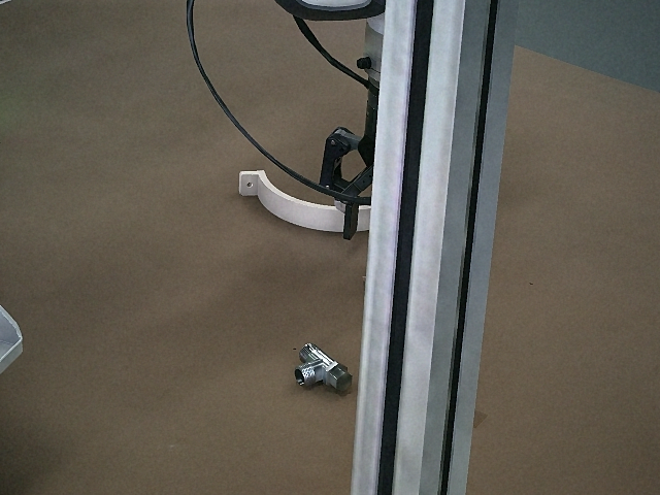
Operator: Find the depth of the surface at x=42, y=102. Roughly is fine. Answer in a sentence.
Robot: The camera is 2.1 meters from the surface at x=42, y=102.
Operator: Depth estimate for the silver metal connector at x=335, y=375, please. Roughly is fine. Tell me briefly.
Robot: About 1.6 meters.
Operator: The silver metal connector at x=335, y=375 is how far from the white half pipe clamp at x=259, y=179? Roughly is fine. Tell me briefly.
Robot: Roughly 0.3 meters.
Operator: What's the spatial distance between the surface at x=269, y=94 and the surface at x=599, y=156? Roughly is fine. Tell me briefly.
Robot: ~0.4 meters
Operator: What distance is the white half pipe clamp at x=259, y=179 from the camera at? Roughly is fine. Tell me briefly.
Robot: About 1.9 meters from the camera.
